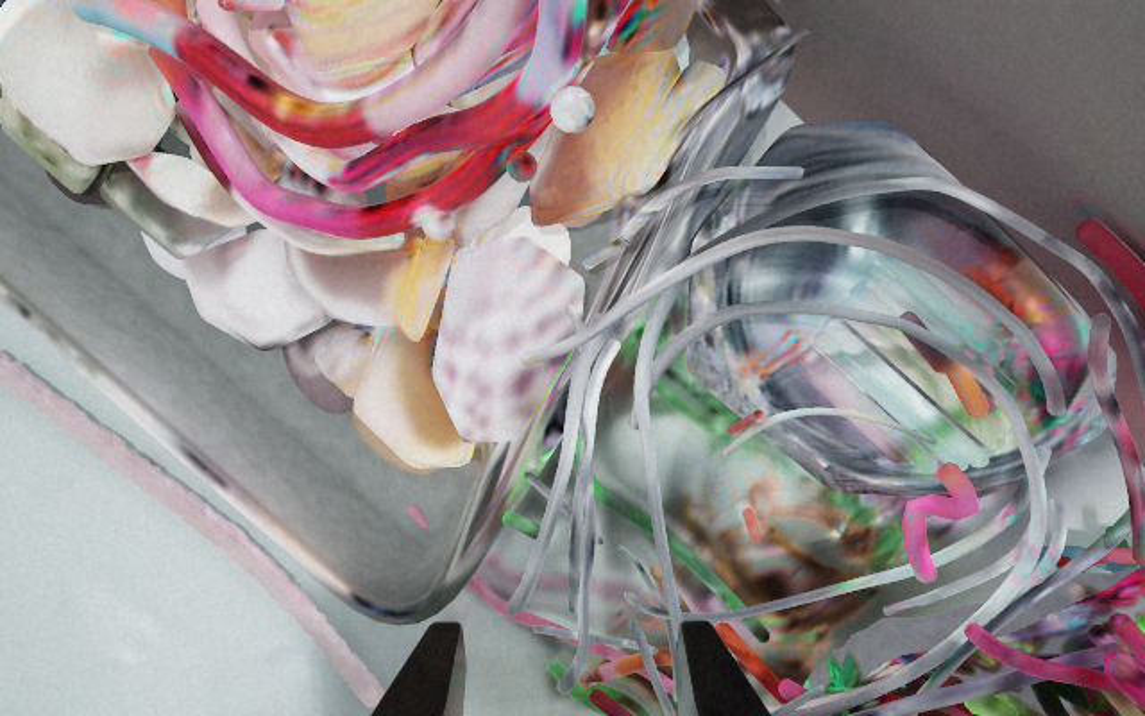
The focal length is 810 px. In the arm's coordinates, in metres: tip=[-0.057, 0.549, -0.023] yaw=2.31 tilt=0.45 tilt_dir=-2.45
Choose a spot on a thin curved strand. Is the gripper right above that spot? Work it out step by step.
Thin curved strand: at (1092, 272)
Going straight down, the gripper lands at: (564, 488)
Offset right in the picture ≈ 0.115 m
Offset up in the picture ≈ 0.049 m
Picture right, in the arm's axes = (cos(yaw), sin(yaw)) = (cos(2.31), sin(2.31)) = (-0.674, 0.739)
Picture up, in the arm's axes = (-sin(yaw), cos(yaw)) = (-0.739, -0.674)
Move = offset right × picture right + offset up × picture up = 0.115 × (-0.674, 0.739) + 0.049 × (-0.739, -0.674) = (-0.114, 0.052) m
Goal = tip + move = (-0.057, 0.549) + (-0.114, 0.052) = (-0.171, 0.601) m
Length of the move = √((-0.114)² + 0.052²) = 0.125 m
Lined up (within 0.02 m)? 0.125 ≥ 0.02, so no
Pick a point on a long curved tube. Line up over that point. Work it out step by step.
Long curved tube: at (174, 43)
Going straight down, the gripper lands at: (564, 488)
Offset right in the picture ≈ -0.093 m
Offset up in the picture ≈ 0.103 m
Picture right, in the arm's axes = (cos(yaw), sin(yaw)) = (cos(2.31), sin(2.31)) = (-0.674, 0.739)
Picture up, in the arm's axes = (-sin(yaw), cos(yaw)) = (-0.739, -0.674)
Move = offset right × picture right + offset up × picture up = -0.093 × (-0.674, 0.739) + 0.103 × (-0.739, -0.674) = (-0.013, -0.138) m
Goal = tip + move = (-0.057, 0.549) + (-0.013, -0.138) = (-0.070, 0.411) m
Length of the move = √((-0.013)² + (-0.138)²) = 0.139 m
Lined up already (within 0.02 m)? 0.139 ≥ 0.02, so no
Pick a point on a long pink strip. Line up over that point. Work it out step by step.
Long pink strip: at (181, 505)
Going straight down, the gripper lands at: (564, 488)
Offset right in the picture ≈ -0.116 m
Offset up in the picture ≈ -0.024 m
Picture right, in the arm's axes = (cos(yaw), sin(yaw)) = (cos(2.31), sin(2.31)) = (-0.674, 0.739)
Picture up, in the arm's axes = (-sin(yaw), cos(yaw)) = (-0.739, -0.674)
Move = offset right × picture right + offset up × picture up = -0.116 × (-0.674, 0.739) + (-0.024) × (-0.739, -0.674) = (0.096, -0.070) m
Goal = tip + move = (-0.057, 0.549) + (0.096, -0.070) = (0.039, 0.479) m
Length of the move = √(0.096² + (-0.070)²) = 0.119 m
Lined up already (within 0.02 m)? 0.119 ≥ 0.02, so no
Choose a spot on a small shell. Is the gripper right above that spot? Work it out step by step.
Small shell: at (251, 281)
Going straight down, the gripper lands at: (564, 488)
Offset right in the picture ≈ -0.086 m
Offset up in the picture ≈ 0.045 m
Picture right, in the arm's axes = (cos(yaw), sin(yaw)) = (cos(2.31), sin(2.31)) = (-0.674, 0.739)
Picture up, in the arm's axes = (-sin(yaw), cos(yaw)) = (-0.739, -0.674)
Move = offset right × picture right + offset up × picture up = -0.086 × (-0.674, 0.739) + 0.045 × (-0.739, -0.674) = (0.025, -0.094) m
Goal = tip + move = (-0.057, 0.549) + (0.025, -0.094) = (-0.032, 0.455) m
Length of the move = √(0.025² + (-0.094)²) = 0.097 m
Lined up (within 0.02 m)? 0.097 ≥ 0.02, so no
